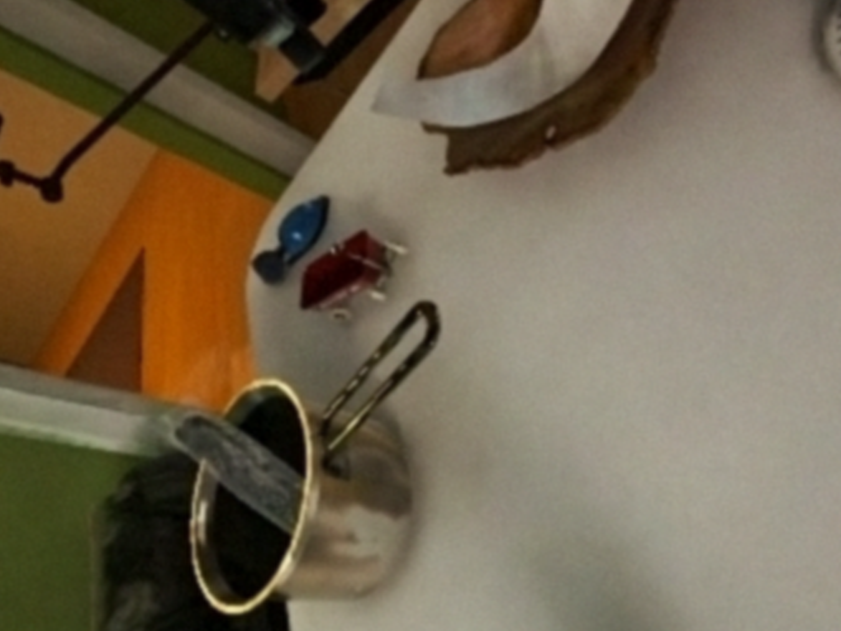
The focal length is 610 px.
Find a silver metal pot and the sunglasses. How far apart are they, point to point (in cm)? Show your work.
Silver metal pot: at (244, 543), depth ≈ 51.2 cm
Sunglasses: at (307, 221), depth ≈ 67.1 cm
Gap across the image ≈ 31.1 cm
Depth gap = 67.1 - 51.2 = 15.9 cm
Total distance = √(gap across the image² + depth gap²) = √(31.1² + 15.9²) = 34.9 cm
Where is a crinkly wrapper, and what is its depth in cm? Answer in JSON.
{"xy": [234, 449], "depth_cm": 48.2}
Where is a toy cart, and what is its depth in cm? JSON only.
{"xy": [360, 264], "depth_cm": 55.2}
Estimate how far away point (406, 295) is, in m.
0.529
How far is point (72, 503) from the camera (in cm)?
108.4
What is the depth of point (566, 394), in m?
0.377
